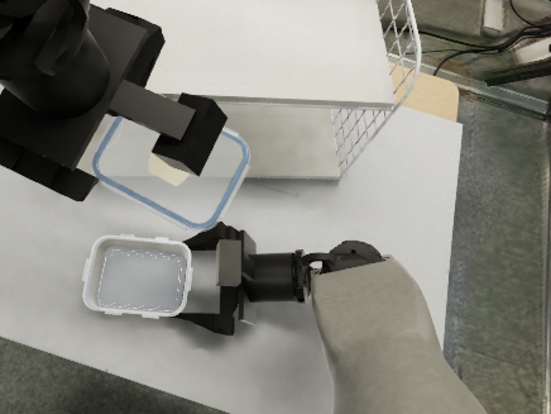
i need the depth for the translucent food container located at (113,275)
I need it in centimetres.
51.8 cm
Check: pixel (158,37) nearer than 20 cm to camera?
No
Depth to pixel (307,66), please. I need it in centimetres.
43.4 cm
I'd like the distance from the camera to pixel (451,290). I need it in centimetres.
129.9 cm
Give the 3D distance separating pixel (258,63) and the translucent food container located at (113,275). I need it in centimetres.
31.9 cm
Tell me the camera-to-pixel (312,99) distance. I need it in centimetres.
42.1 cm
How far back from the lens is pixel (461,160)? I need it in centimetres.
146.4 cm
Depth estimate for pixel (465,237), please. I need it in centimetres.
136.7 cm
